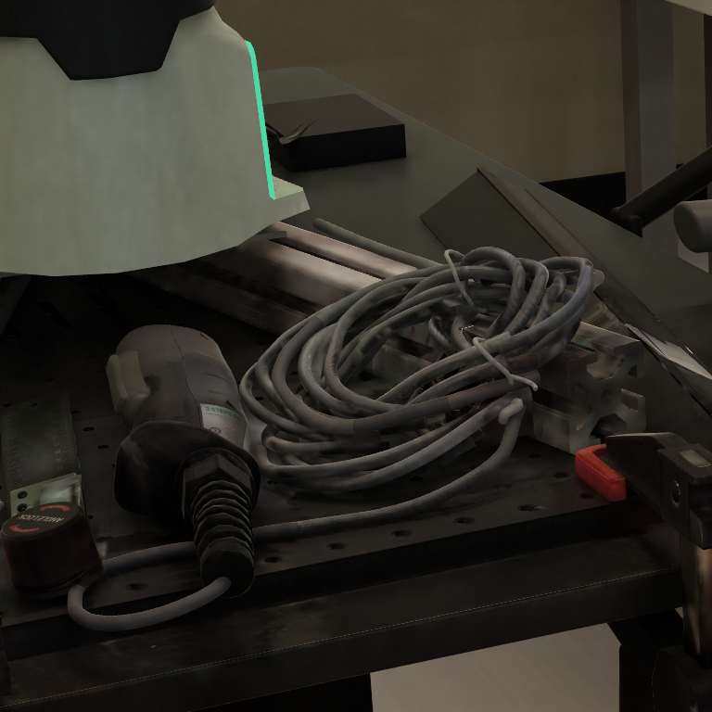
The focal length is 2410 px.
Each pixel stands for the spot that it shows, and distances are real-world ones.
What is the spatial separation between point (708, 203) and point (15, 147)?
1.085 ft

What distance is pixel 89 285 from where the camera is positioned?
4.098ft

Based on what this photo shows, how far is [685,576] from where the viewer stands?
0.871 metres

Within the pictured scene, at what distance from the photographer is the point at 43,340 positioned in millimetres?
1160

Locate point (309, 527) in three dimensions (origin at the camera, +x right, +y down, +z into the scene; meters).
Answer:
(-0.017, 0.064, 0.896)

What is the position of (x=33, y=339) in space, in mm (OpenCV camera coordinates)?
(-155, -8, 1163)

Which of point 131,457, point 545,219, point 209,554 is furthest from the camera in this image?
point 545,219

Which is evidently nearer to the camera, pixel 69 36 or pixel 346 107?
pixel 69 36

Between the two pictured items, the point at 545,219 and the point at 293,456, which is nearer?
the point at 293,456

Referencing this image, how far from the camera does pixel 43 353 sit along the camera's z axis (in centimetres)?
114.0

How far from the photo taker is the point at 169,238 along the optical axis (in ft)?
3.495

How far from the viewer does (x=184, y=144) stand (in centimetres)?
106.9

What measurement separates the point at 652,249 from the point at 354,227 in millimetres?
181

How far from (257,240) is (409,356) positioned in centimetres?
14.0

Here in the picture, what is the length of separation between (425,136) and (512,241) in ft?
1.087

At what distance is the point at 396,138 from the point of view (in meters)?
1.512

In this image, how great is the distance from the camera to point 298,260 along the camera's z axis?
1.113m
